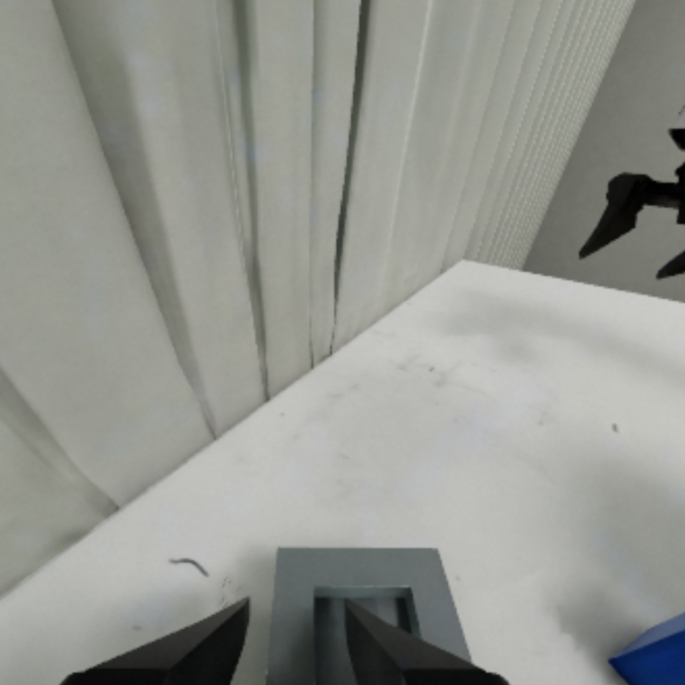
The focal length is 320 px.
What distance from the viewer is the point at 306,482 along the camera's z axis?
284 millimetres

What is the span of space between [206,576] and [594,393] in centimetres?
51.2

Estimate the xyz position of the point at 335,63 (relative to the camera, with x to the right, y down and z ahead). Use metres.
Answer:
(-0.013, -0.237, 0.342)

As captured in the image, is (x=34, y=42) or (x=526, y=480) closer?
(x=34, y=42)

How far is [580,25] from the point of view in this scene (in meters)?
1.189

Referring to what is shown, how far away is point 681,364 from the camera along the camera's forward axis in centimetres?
54.2

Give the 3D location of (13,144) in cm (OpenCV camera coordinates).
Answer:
(-15.9, -9.0, 15.8)

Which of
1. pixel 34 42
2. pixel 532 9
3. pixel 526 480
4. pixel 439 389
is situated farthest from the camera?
pixel 532 9

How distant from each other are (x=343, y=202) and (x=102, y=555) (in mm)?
452

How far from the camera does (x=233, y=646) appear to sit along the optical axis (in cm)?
10.2

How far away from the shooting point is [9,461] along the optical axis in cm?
17.2

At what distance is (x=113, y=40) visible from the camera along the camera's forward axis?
0.636ft

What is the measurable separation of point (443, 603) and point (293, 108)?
1.215 ft

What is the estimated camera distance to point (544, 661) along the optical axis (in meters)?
0.183

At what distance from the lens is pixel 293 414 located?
0.368m

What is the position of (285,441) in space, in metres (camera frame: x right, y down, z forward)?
(-0.066, 0.116, 0.328)

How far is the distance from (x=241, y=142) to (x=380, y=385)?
298mm

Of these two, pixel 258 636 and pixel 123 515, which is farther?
pixel 123 515

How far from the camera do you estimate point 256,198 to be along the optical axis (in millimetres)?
307

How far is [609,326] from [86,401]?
31.16 inches

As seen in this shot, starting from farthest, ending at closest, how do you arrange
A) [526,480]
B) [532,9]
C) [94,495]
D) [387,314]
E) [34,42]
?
[532,9]
[387,314]
[526,480]
[94,495]
[34,42]

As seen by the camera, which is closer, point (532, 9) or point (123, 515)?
point (123, 515)

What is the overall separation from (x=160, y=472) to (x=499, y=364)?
473 millimetres
